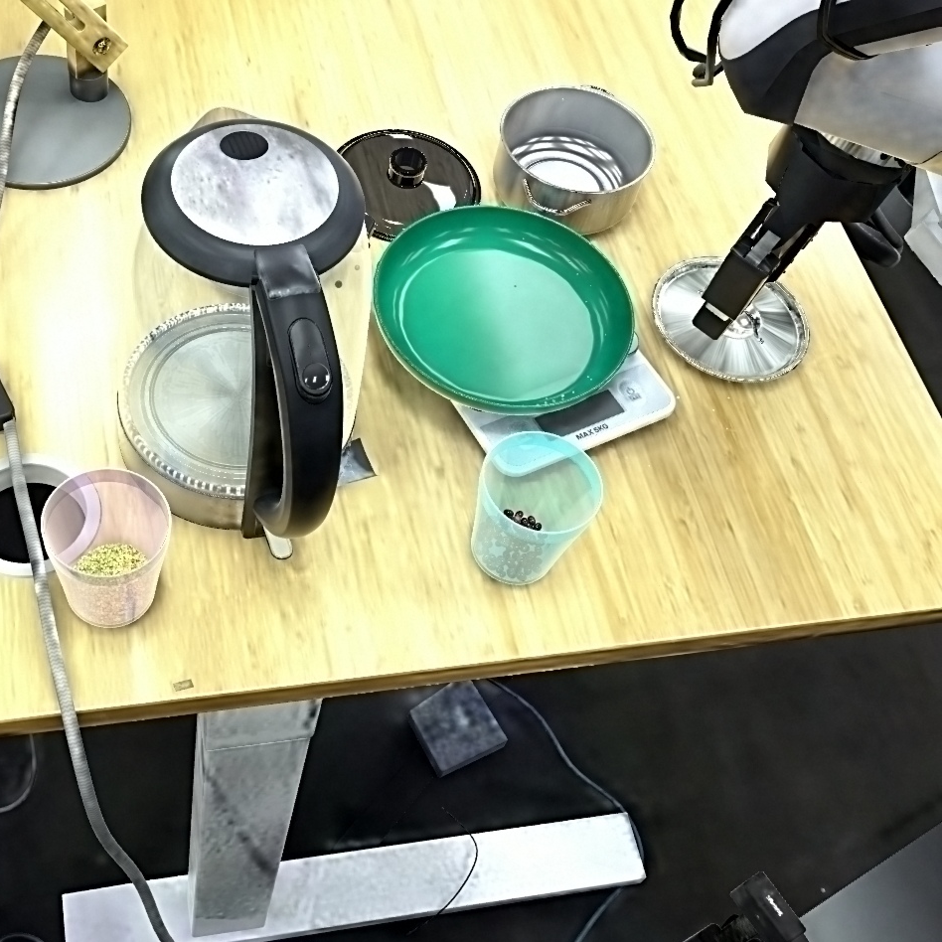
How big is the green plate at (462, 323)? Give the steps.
True span ≈ 18.6 cm
Edges: (373, 284), (633, 336)
Span in the image = √((633 - 373)² + (336 - 284)²) = 265 px
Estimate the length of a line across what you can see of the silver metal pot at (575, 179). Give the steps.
True span ≈ 12.1 cm
Edges: (499, 125), (642, 181)
Span in the image = √((642 - 499)² + (181 - 125)²) = 154 px
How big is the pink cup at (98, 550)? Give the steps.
True span ≈ 9.7 cm
Edges: (80, 617), (121, 469)
Span in the image = √((121 - 80)² + (617 - 469)²) = 154 px
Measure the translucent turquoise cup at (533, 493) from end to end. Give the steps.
True span ≈ 9.9 cm
Edges: (475, 559), (576, 446)
Span in the image = √((576 - 475)² + (559 - 446)²) = 152 px
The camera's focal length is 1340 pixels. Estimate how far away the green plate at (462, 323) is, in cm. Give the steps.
Distance = focal length · true span / span in the image = 1340 · 18.6 / 265 = 94.1 cm
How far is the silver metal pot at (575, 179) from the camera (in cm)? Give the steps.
Distance = focal length · true span / span in the image = 1340 · 12.1 / 154 = 105.3 cm
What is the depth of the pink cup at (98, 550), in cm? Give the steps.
Distance = focal length · true span / span in the image = 1340 · 9.7 / 154 = 84.4 cm
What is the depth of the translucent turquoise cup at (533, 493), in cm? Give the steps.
Distance = focal length · true span / span in the image = 1340 · 9.9 / 152 = 87.3 cm
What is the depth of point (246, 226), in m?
0.70
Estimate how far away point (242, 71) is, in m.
1.12
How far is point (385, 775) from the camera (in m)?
1.63
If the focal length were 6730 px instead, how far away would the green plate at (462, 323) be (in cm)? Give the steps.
Distance = focal length · true span / span in the image = 6730 · 18.6 / 265 = 472.4 cm
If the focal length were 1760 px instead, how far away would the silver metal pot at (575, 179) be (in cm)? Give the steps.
Distance = focal length · true span / span in the image = 1760 · 12.1 / 154 = 138.3 cm
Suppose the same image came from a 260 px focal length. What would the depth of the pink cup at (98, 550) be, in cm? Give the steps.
Distance = focal length · true span / span in the image = 260 · 9.7 / 154 = 16.4 cm
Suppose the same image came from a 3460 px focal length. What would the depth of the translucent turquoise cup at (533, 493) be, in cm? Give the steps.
Distance = focal length · true span / span in the image = 3460 · 9.9 / 152 = 225.4 cm
